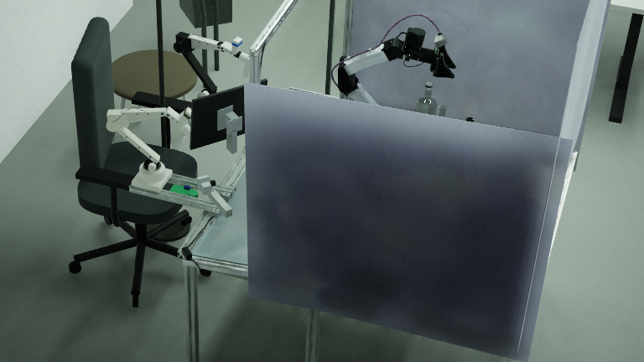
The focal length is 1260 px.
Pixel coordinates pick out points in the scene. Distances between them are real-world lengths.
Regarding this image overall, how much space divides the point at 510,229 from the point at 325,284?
0.76 metres

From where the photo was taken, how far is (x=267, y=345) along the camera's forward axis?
5.41 meters

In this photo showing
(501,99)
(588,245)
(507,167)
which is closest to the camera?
(507,167)

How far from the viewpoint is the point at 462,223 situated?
166.84 inches

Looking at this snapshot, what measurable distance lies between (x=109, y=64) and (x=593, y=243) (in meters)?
2.43

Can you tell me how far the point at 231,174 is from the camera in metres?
5.15

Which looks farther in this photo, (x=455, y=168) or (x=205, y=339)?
(x=205, y=339)

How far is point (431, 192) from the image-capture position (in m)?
4.20

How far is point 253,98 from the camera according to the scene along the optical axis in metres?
4.16

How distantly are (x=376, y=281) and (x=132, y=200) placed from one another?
4.454 feet

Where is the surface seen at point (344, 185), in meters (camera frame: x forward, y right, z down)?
(4.285, 0.075, 0.016)

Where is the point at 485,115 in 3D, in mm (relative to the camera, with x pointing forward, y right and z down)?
(5417, 702, -282)

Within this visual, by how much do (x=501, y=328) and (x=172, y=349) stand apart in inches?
61.76

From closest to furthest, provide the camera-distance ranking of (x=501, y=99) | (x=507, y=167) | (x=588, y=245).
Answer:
(x=507, y=167) < (x=501, y=99) < (x=588, y=245)

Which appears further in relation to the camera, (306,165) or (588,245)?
(588,245)

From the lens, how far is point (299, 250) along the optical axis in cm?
452.1

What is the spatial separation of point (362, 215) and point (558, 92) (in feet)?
4.37

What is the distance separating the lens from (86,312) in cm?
552.2

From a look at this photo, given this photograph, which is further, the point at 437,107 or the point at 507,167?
the point at 437,107

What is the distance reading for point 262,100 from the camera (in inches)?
163.59

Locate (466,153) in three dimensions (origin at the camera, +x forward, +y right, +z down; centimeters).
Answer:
(406.5, 46.5, -8.8)

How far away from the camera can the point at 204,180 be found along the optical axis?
4555mm

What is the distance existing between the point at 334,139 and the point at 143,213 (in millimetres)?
1417
